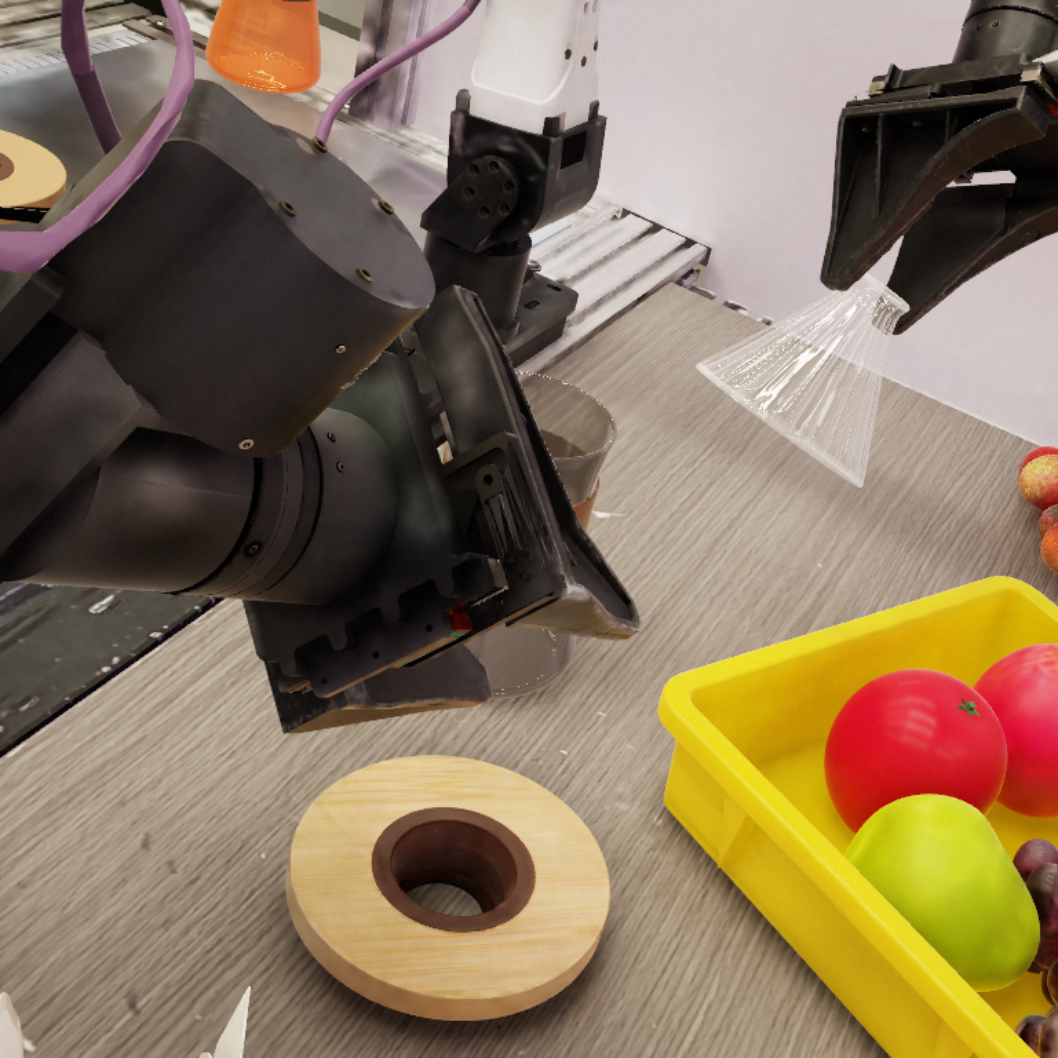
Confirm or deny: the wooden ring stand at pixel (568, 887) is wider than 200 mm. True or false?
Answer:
false
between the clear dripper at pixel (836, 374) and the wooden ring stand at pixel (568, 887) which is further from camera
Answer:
the clear dripper
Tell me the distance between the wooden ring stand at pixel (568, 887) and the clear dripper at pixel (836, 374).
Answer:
256 mm
